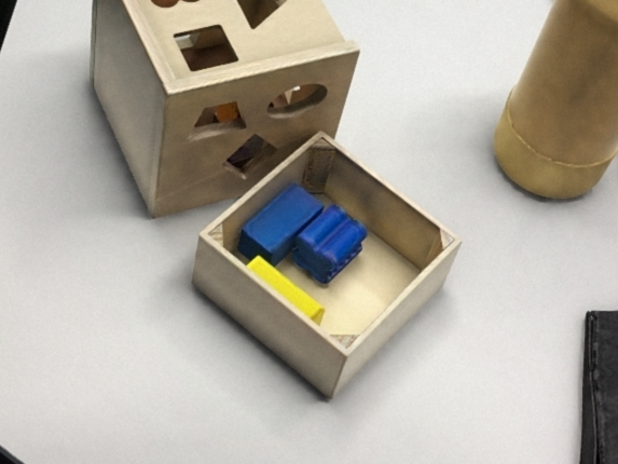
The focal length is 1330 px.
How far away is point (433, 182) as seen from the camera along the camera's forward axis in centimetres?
102.3

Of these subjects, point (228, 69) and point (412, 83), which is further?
point (412, 83)

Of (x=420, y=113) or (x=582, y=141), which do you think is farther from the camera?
(x=420, y=113)

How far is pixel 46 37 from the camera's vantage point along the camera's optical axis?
104.2 cm

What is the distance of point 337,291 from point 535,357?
15.0 cm

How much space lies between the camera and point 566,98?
0.94 m

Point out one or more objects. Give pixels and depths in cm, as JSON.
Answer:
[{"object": "wooden shape sorter box", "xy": [152, 131], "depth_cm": 89.9}, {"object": "tan water bottle", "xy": [573, 91], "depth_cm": 93.5}]

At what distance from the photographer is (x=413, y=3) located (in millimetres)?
1129

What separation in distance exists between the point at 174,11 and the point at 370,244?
22.2cm

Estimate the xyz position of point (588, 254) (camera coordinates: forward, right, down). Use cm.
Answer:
(100.9, 21.2, 1.7)

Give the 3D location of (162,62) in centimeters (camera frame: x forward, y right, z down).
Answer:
(86.0, -9.5, -11.0)

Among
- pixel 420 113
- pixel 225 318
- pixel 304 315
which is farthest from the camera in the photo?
pixel 420 113

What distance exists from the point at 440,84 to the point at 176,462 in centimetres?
40.0

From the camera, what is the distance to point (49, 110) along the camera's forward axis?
1002mm

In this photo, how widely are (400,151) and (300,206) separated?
4.89 inches

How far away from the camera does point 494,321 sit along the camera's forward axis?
3.152 feet

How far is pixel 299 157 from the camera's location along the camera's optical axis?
3.086ft

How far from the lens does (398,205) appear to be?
3.082ft
